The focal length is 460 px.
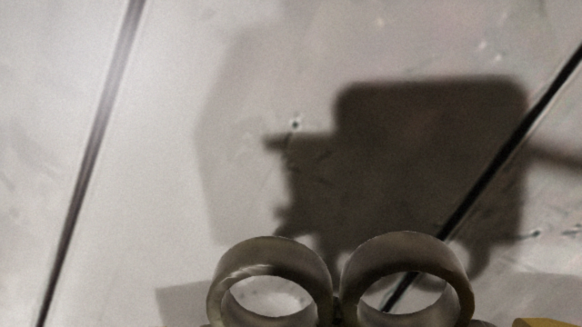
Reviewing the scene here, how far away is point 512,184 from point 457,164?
0.052 ft

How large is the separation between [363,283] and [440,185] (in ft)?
0.184

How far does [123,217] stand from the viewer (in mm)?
125

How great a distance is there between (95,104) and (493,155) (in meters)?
0.098

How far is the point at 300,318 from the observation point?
8.3 cm

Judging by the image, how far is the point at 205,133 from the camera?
0.113 metres

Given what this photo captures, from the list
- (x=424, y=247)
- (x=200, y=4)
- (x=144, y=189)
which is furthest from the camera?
(x=144, y=189)

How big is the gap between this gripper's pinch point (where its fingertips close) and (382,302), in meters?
0.050

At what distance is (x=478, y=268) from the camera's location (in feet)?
0.428

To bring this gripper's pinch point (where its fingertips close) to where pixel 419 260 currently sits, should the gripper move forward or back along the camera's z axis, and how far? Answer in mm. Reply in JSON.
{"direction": "back", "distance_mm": 22}

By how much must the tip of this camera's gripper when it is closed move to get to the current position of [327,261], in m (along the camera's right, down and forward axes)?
(0.001, -0.008, 0.040)

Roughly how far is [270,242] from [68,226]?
0.077 metres

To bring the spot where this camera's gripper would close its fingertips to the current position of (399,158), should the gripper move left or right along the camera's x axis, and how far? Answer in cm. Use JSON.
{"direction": "right", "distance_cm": 1.8}

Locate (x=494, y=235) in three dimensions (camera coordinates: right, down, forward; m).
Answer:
(0.056, 0.020, 0.125)

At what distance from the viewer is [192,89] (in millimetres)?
108

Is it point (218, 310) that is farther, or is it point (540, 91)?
point (540, 91)

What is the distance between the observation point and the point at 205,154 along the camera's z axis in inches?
4.56

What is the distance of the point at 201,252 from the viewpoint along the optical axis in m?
0.130

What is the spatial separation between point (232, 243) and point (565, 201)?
89 millimetres

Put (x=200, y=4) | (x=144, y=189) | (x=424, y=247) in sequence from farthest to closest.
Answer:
1. (x=144, y=189)
2. (x=200, y=4)
3. (x=424, y=247)

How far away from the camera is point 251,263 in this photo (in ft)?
0.234

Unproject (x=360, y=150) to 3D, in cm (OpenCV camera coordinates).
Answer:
(1.7, -0.3, 11.5)

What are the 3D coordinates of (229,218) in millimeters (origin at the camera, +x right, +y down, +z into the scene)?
(-17, 15, 124)

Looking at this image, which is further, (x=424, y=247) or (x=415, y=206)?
(x=415, y=206)

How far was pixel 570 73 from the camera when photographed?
4.13 inches

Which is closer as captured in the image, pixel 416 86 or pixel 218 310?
pixel 218 310

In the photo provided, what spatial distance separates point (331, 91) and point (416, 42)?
0.022m
